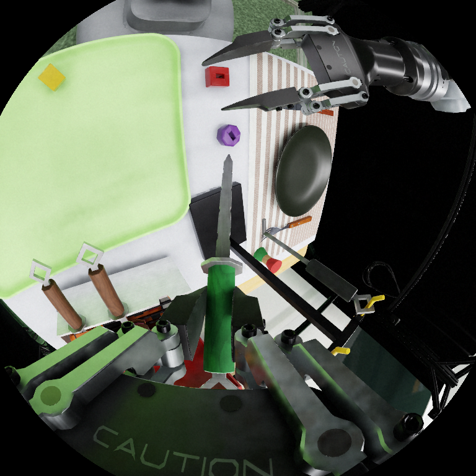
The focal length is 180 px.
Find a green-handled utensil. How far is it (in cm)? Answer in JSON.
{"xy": [220, 349], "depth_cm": 8.9}
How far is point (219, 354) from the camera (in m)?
0.09
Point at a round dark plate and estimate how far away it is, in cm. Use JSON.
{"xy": [300, 194], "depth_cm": 40.7}
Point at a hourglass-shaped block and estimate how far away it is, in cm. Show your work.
Location: (275, 268)
Endpoints: (256, 250), (279, 268)
Size in pixels = √((279 − 256)² + (268 − 250)²) = 29 px
Physical size ≈ 6.7 cm
Distance from the camera = focal length × physical size ÷ size in pixels = 180 × 6.7 ÷ 29 = 41.6 cm
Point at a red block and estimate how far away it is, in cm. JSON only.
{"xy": [224, 77], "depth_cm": 17.6}
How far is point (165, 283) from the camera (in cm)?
23.2
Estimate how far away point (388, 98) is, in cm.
59.8
